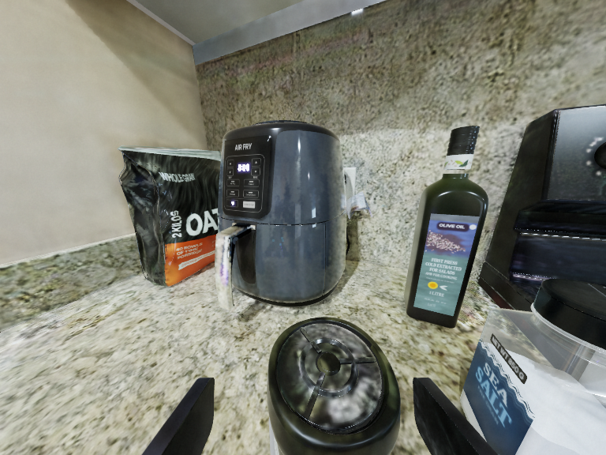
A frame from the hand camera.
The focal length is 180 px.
1. Depth to the black bag at x=172, y=201, please. Measure in inches.
about 16.2 in
2. Find the distance between the surface at x=223, y=355 and the camera. Measure in inches.
about 10.0 in
3. Tell me how far into the scene the air fryer at x=310, y=161 sits, measured from the camera. Measure in inches.
about 10.9 in
4. Who is nearer to the camera, the surface at x=284, y=41 or the dark glass bottle at x=439, y=283?
the dark glass bottle at x=439, y=283
5. between the surface at x=88, y=443 and the surface at x=363, y=83 which is further from camera
the surface at x=363, y=83
6. How far are the dark glass bottle at x=439, y=283 and the air fryer at x=310, y=161 from each other, in inches?
about 10.9 in
7. Tell me the distance from the viewpoint to the surface at x=188, y=211. Measure in inches.
about 17.5 in
8. What's the depth to the surface at x=562, y=99, in inches?
about 12.2 in
